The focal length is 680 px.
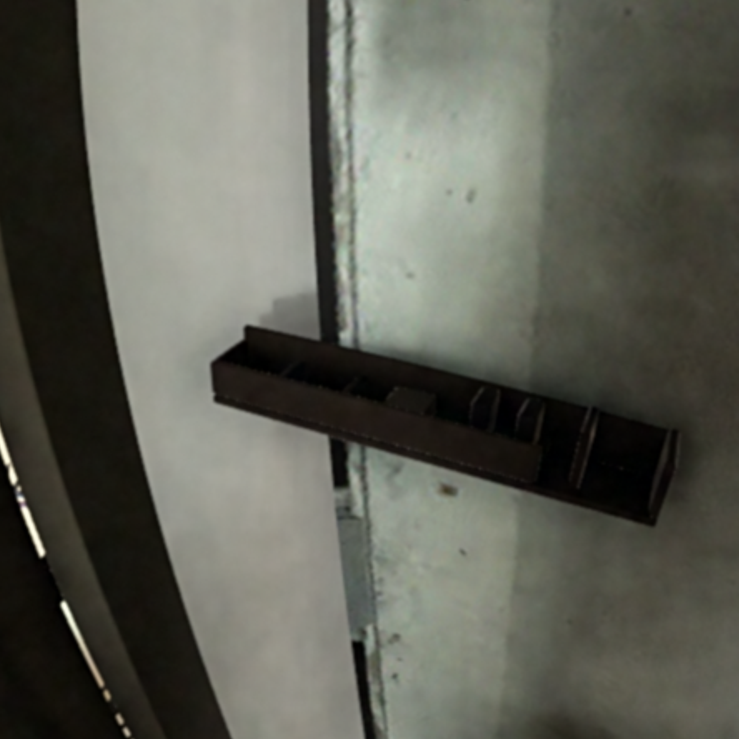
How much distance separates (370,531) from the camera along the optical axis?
11.2 cm

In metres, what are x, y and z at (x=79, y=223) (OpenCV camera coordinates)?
(-0.035, -0.018, 0.077)

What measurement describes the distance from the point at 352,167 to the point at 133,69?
0.032m

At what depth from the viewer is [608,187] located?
0.076 meters

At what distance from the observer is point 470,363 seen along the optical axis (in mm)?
95

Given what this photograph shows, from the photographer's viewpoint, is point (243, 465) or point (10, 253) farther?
point (243, 465)

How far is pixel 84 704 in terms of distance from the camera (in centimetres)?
8.8

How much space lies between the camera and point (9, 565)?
2.98 inches

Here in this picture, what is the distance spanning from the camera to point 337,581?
146mm

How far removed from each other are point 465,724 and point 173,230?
112 mm

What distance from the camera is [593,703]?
0.107 metres

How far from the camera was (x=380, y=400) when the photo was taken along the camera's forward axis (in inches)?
3.79

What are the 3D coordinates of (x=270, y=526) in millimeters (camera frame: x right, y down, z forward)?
(-19, 30, 128)

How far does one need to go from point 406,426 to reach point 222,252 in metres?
0.042

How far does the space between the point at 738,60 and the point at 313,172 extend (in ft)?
0.178

